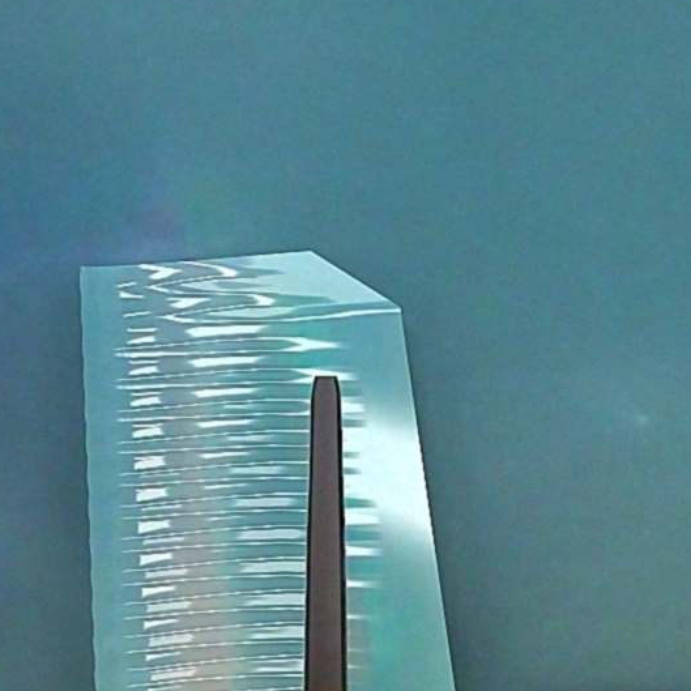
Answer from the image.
Estimate the distance from the camera to the spot at x=321, y=514. [cm]
16.6 cm
What's the distance to the spot at x=320, y=591 from the camera position, in cm?
16.6 cm
Compute the depth of the spot at x=315, y=606 in camera coordinates. [cm]
16.6 cm
is the spot at x=319, y=601 further away than 20 cm from cam
nope
Give me the range from the camera to the spot at x=331, y=527. [cm]
16.6 cm
Where along the depth axis is the spot at x=333, y=661, counting from the camera, in cm?
16.6 cm
How far away from the viewer does the spot at x=315, y=480 sit, in cm?
16.6 cm
